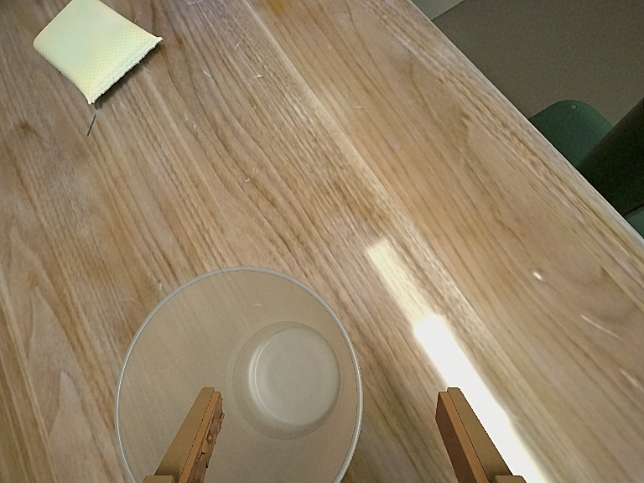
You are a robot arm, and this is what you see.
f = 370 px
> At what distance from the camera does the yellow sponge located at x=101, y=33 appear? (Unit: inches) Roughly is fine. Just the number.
12
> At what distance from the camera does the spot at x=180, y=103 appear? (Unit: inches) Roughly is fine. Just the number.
12
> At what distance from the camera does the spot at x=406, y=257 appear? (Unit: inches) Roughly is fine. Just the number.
10
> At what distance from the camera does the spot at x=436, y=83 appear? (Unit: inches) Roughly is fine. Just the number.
11
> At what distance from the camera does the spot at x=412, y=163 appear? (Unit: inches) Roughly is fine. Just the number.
10
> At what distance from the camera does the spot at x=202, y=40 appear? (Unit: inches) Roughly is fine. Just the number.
13
